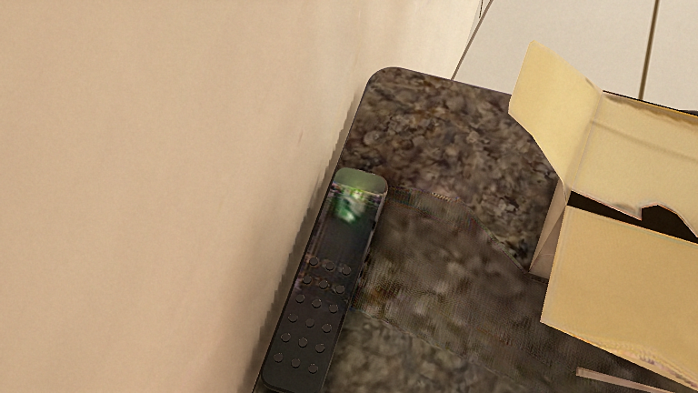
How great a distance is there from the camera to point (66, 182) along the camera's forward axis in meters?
0.197

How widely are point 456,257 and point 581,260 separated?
0.381 feet

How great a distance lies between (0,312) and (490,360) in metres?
0.329

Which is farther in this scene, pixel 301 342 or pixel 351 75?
pixel 351 75

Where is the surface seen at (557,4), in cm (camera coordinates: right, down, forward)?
(46.9, -43.3, 166.2)

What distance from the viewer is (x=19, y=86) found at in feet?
0.548

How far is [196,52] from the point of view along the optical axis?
0.837 ft

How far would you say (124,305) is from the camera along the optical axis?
253 millimetres

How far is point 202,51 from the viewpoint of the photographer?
259 millimetres

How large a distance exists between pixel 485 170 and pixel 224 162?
0.818 ft

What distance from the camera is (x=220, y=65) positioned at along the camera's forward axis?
0.279 m

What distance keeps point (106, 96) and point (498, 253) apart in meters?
0.332

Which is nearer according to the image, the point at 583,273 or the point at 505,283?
the point at 583,273

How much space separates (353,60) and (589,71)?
1.196m

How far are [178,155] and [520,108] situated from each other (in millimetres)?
196

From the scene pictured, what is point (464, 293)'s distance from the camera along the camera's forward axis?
1.554 ft

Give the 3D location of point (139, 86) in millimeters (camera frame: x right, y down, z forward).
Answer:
(-63, -33, 222)

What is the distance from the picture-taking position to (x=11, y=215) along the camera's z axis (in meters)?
0.177

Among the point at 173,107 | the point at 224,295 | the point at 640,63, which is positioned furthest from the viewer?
the point at 640,63

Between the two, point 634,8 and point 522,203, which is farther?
point 634,8

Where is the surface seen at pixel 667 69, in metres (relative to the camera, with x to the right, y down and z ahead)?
(0.679, -0.270, 1.574)

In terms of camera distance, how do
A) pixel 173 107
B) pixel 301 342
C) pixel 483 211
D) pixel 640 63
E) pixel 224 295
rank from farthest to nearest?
pixel 640 63
pixel 483 211
pixel 301 342
pixel 224 295
pixel 173 107

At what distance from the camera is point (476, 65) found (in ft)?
5.230
